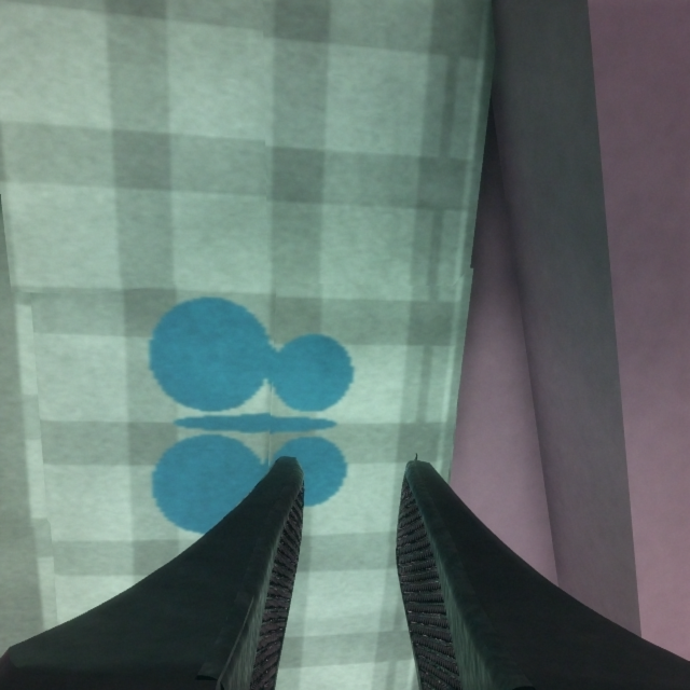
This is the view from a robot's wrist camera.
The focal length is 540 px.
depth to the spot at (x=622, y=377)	0.128 meters
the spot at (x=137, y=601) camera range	0.063 meters
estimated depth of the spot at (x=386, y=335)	0.164 meters
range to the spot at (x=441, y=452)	0.179 meters
